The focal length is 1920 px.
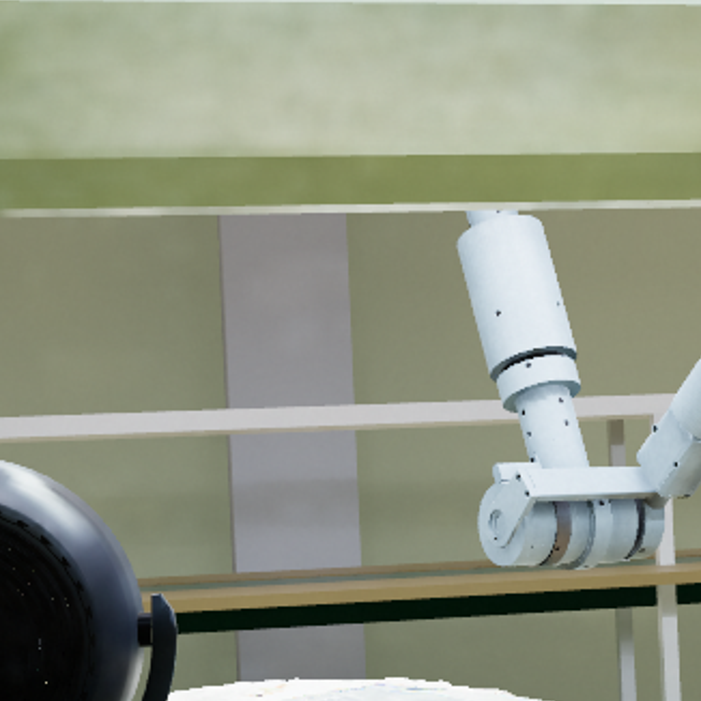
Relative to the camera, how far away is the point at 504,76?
80.7 centimetres

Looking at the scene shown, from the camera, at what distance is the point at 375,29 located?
718 mm

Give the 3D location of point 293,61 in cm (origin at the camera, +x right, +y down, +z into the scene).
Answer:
(-2.2, -11.3, 76.9)

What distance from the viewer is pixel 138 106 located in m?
0.849

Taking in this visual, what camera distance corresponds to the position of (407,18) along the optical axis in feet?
2.306

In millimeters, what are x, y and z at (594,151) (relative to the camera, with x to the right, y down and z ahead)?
(127, -103, 1000)

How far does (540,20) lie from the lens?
711 millimetres

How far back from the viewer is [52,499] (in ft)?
3.173

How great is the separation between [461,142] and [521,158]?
5.1 cm

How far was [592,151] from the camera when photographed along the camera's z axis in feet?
3.281

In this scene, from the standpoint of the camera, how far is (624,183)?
1.006 m

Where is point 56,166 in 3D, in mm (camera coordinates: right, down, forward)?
(-144, -90, 973)

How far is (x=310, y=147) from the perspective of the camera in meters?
0.963
